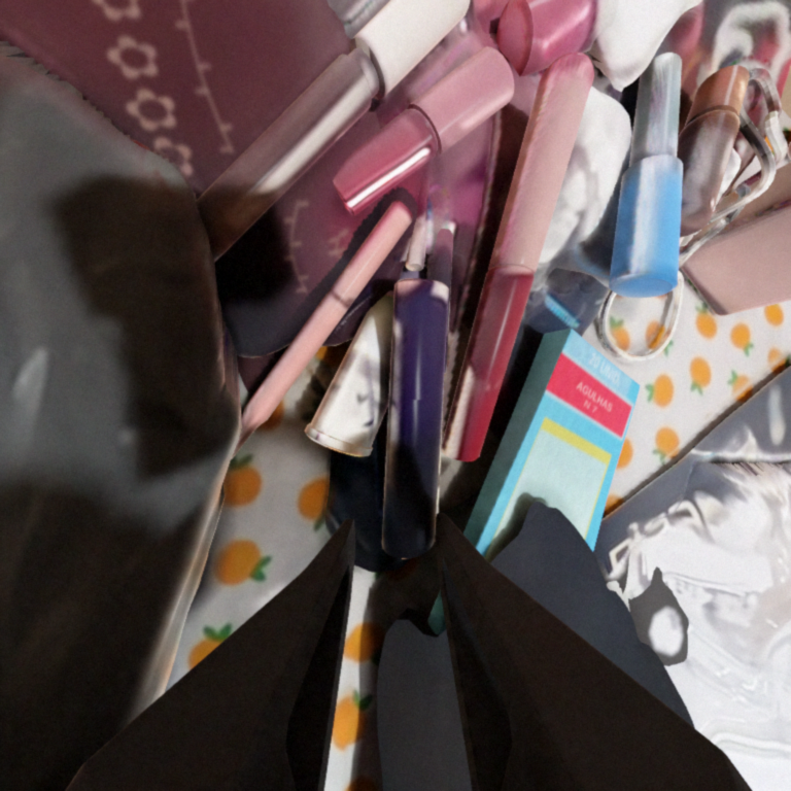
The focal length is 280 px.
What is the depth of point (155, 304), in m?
0.06
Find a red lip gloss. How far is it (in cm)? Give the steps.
Location: (463, 421)
Opposite edges: (457, 460), (513, 264)
Size in the image = sqrt((513 - 457)**2 + (460 - 264)**2) = 204 px
Actual size ~ 7.2 cm
Distance = focal length * actual size / size in the image = 280 * 7.2 / 204 = 9.9 cm
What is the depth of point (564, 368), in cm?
11.1
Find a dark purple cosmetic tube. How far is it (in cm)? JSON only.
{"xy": [421, 443], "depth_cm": 9.2}
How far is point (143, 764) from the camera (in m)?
0.03
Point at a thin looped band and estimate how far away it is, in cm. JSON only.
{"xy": [758, 141], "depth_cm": 11.1}
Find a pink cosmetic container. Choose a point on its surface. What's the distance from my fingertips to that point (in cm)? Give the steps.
Where the fingertips would meet: at (395, 530), depth ~ 10.5 cm
Pink cosmetic container: at (397, 152), depth ~ 8.7 cm
Forward = object depth - fingertip depth = 8.7 - 10.5 = -1.8 cm
Right of the fingertips ~ 0.1 cm
Down from the fingertips ~ -12.7 cm
Total distance = sqrt(forward**2 + right**2 + down**2) = sqrt((-1.8)**2 + 0.1**2 + (-12.7)**2) = 12.8 cm
